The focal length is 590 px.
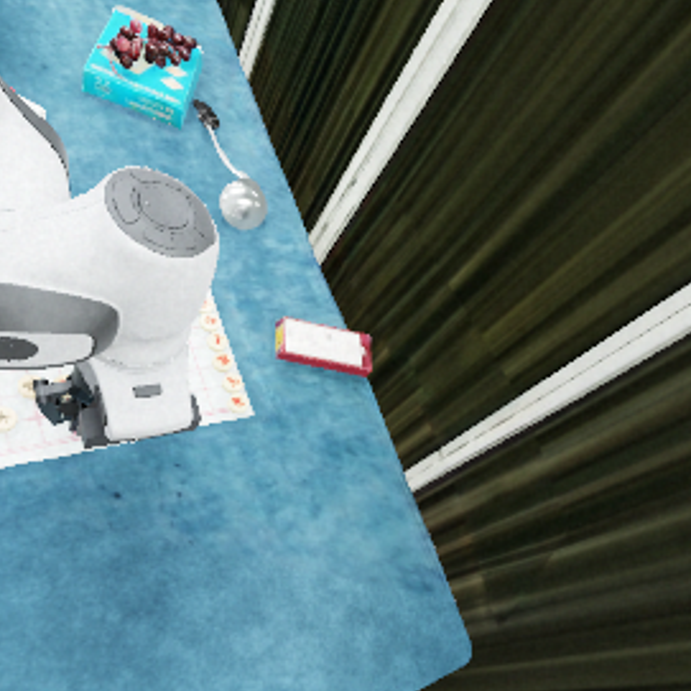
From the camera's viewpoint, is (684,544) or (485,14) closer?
(684,544)

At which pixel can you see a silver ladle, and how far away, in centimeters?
(240,212), 86.1 centimeters

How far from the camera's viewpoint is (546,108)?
636 millimetres

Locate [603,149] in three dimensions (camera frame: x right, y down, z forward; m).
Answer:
(0.268, -0.200, 0.599)

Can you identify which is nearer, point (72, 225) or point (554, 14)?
point (72, 225)

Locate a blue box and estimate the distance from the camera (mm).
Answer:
(167, 98), 903 mm

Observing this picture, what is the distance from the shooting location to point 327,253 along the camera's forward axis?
100.0 cm

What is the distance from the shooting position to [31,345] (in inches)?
14.79

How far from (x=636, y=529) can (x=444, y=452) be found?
1.120 ft

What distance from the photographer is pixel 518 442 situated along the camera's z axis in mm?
767

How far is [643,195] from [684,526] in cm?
33.3

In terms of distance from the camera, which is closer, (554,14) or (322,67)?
(554,14)

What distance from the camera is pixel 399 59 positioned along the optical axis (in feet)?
2.632

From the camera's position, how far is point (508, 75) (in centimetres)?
66.0

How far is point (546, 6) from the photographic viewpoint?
610 millimetres

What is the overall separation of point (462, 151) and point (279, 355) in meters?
0.348

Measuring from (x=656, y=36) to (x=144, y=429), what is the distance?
22.31 inches

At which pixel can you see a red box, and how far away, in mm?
(309, 337), 806 mm

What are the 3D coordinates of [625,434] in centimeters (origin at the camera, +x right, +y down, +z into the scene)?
(31.1, 10.0, 61.9)

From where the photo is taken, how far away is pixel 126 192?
1.208 feet
